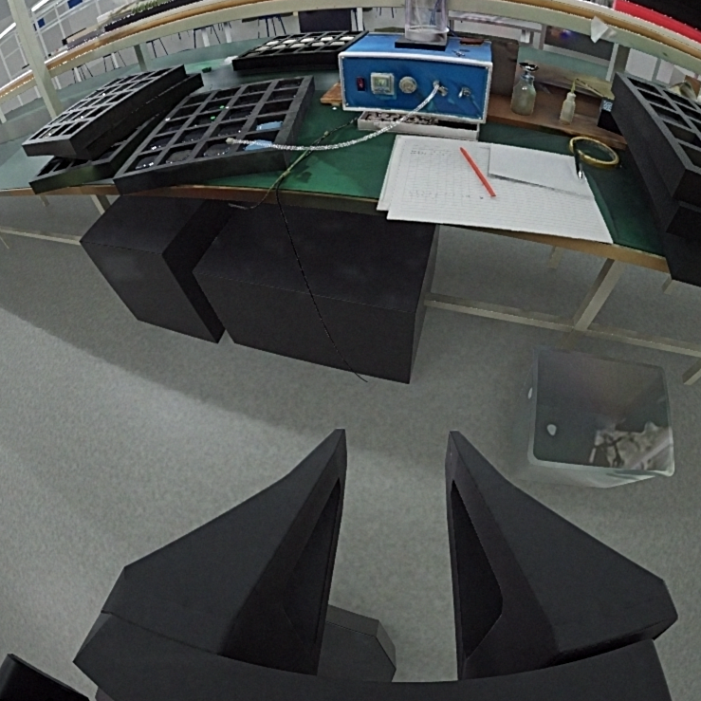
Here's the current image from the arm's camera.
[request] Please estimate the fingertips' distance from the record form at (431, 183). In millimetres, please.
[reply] 438 mm.
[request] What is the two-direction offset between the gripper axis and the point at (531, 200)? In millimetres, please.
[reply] Right 179 mm / up 35 mm.
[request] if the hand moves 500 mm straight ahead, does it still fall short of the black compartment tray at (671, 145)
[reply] No.
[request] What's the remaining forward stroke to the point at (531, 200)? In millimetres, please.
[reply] 409 mm.
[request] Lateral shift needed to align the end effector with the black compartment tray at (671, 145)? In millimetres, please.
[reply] Right 300 mm.
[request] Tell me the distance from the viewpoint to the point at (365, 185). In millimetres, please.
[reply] 493 mm.
